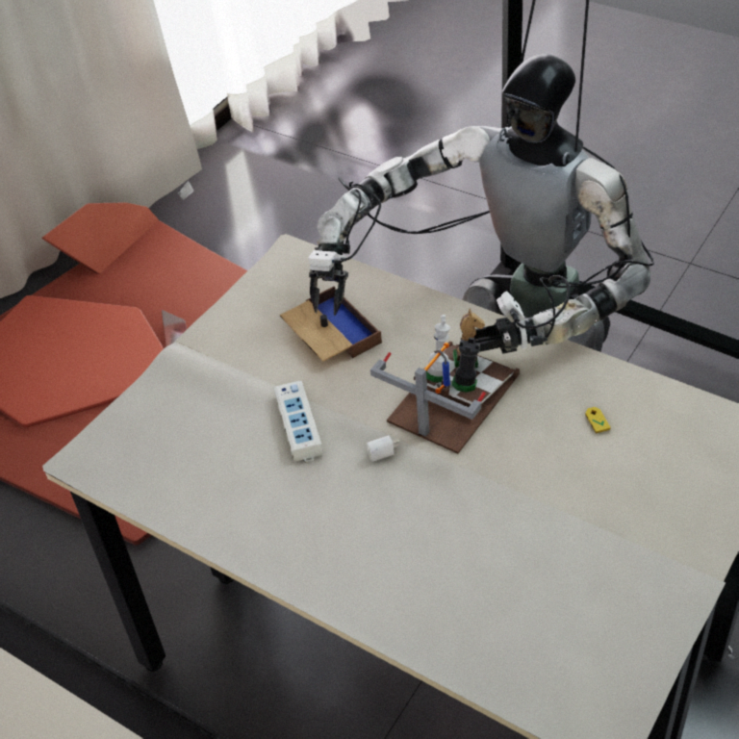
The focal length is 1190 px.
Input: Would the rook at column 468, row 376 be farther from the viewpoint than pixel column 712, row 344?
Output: no
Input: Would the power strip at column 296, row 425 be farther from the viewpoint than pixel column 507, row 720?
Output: yes
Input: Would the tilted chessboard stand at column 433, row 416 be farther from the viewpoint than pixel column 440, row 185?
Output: no
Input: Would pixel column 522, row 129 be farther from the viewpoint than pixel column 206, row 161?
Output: no
